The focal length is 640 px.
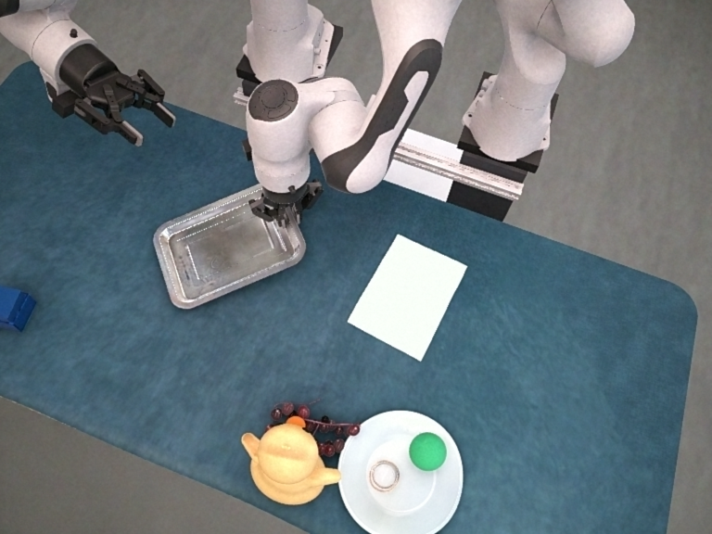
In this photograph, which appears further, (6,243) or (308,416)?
(6,243)

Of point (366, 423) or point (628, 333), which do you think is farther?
point (628, 333)

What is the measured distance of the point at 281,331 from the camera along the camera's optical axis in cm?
114.7

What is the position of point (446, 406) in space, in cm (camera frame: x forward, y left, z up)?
(110.4, -15.5, -24.0)

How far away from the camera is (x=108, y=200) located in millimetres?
1245

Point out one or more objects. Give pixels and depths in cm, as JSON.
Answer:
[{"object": "white rectangular sheet", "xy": [411, 305], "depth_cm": 118.2}, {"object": "yellow plush toy", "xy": [302, 470], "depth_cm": 87.1}, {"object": "metal tray", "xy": [230, 250], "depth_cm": 118.7}, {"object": "green ball", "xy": [424, 453], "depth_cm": 100.8}]

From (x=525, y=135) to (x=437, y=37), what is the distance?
1.734 feet

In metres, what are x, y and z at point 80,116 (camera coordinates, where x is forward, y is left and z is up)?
(0.964, 0.413, 0.226)

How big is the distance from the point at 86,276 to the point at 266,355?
1.195 ft

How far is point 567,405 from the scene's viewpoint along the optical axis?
3.665 feet

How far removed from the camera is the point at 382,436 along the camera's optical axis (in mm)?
1068

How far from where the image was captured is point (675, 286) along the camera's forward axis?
123.2cm

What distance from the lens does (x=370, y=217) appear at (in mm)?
1261

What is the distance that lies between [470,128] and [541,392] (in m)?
0.557

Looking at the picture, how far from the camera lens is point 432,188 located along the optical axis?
1.969 m

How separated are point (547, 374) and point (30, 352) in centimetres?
90.1

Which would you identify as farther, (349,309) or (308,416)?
(349,309)

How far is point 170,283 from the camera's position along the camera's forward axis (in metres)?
1.160
